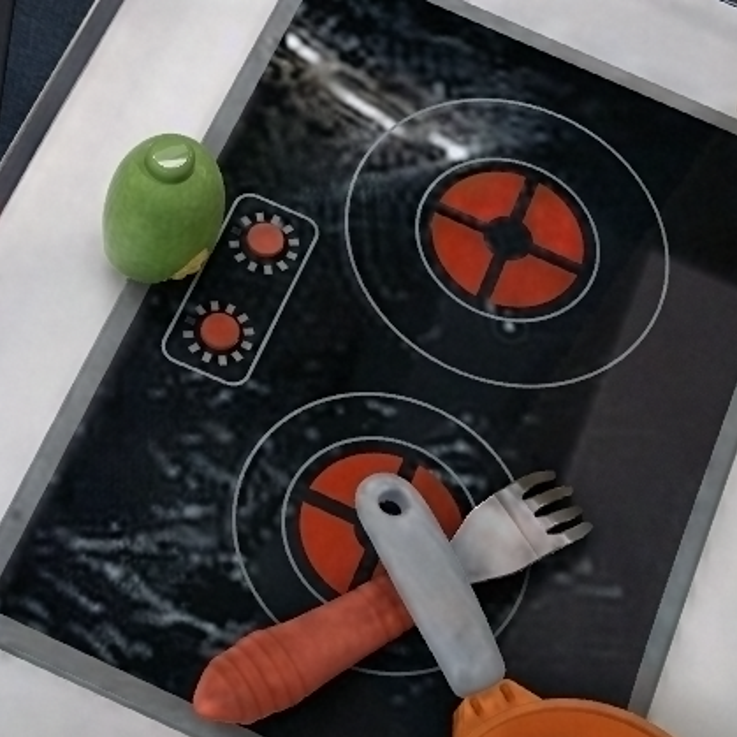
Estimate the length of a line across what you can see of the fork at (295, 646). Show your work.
True span ≈ 2.1 cm
Endpoints: (283, 622), (316, 689)
Apparent span = √((316 − 283)² + (689 − 622)²) = 75 px
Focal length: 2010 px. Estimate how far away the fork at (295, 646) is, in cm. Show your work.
Depth = focal length × true span ÷ apparent span = 2010 × 2.1 ÷ 75 = 56.3 cm
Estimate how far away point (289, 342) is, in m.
0.62
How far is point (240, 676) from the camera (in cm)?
54.4
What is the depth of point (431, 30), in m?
0.68
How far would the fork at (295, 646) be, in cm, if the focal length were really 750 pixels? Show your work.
Depth = focal length × true span ÷ apparent span = 750 × 2.1 ÷ 75 = 21.0 cm
